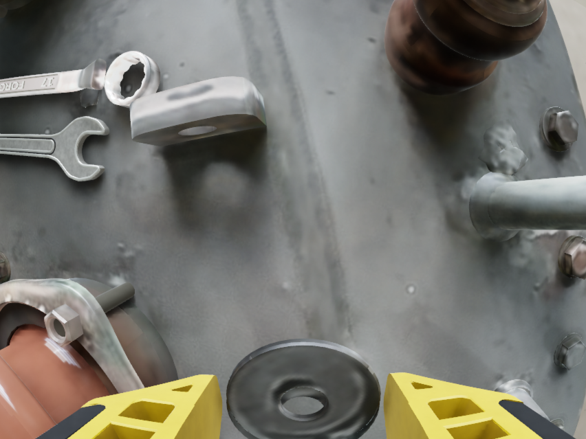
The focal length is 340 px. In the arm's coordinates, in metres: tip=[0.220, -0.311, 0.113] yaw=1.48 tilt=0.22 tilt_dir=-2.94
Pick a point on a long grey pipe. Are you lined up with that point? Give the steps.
Long grey pipe: pixel (574, 209)
Going straight down, the gripper lands at: (312, 306)
Error right in the image ≈ 0.104 m
Error up in the image ≈ 0.049 m
Image right, in the arm's axes = (cos(yaw), sin(yaw)) = (cos(1.48), sin(1.48)) = (0.091, 0.996)
Image up, in the arm's axes = (-sin(yaw), cos(yaw)) = (-0.996, 0.091)
Move = error right × image right + error up × image up = 0.104 × (0.091, 0.996) + 0.049 × (-0.996, 0.091) = (-0.039, 0.108) m
Goal = tip + move = (0.220, -0.311) + (-0.039, 0.108) = (0.181, -0.203) m
Length of the move = √((-0.039)² + 0.108²) = 0.115 m
Lined up (within 0.02 m)? 0.115 ≥ 0.02, so no
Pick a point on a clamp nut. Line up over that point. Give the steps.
Clamp nut: pixel (65, 317)
Going straight down, the gripper lands at: (312, 306)
Error right in the image ≈ -0.093 m
Error up in the image ≈ 0.011 m (as if seen from straight overhead; perspective puts the point's pixel below the landing spot)
Image right, in the arm's axes = (cos(yaw), sin(yaw)) = (cos(1.48), sin(1.48)) = (0.091, 0.996)
Image up, in the arm's axes = (-sin(yaw), cos(yaw)) = (-0.996, 0.091)
Move = error right × image right + error up × image up = -0.093 × (0.091, 0.996) + 0.011 × (-0.996, 0.091) = (-0.019, -0.092) m
Goal = tip + move = (0.220, -0.311) + (-0.019, -0.092) = (0.201, -0.403) m
Length of the move = √((-0.019)² + (-0.092)²) = 0.094 m
Lined up to begin with (within 0.02 m)? 0.094 ≥ 0.02, so no
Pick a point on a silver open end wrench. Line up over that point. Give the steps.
Silver open end wrench: pixel (80, 170)
Going straight down, the gripper lands at: (312, 306)
Error right in the image ≈ -0.120 m
Error up in the image ≈ 0.069 m
Image right, in the arm's axes = (cos(yaw), sin(yaw)) = (cos(1.48), sin(1.48)) = (0.091, 0.996)
Image up, in the arm's axes = (-sin(yaw), cos(yaw)) = (-0.996, 0.091)
Move = error right × image right + error up × image up = -0.120 × (0.091, 0.996) + 0.069 × (-0.996, 0.091) = (-0.080, -0.113) m
Goal = tip + move = (0.220, -0.311) + (-0.080, -0.113) = (0.140, -0.424) m
Length of the move = √((-0.080)² + (-0.113)²) = 0.138 m
Lined up to begin with (within 0.02 m)? 0.138 ≥ 0.02, so no
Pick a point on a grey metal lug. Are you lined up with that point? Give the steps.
Grey metal lug: pixel (190, 108)
Going straight down, the gripper lands at: (312, 306)
Error right in the image ≈ -0.042 m
Error up in the image ≈ 0.086 m
Image right, in the arm's axes = (cos(yaw), sin(yaw)) = (cos(1.48), sin(1.48)) = (0.091, 0.996)
Image up, in the arm's axes = (-sin(yaw), cos(yaw)) = (-0.996, 0.091)
Move = error right × image right + error up × image up = -0.042 × (0.091, 0.996) + 0.086 × (-0.996, 0.091) = (-0.089, -0.034) m
Goal = tip + move = (0.220, -0.311) + (-0.089, -0.034) = (0.131, -0.345) m
Length of the move = √((-0.089)² + (-0.034)²) = 0.095 m
Lined up (within 0.02 m)? 0.095 ≥ 0.02, so no
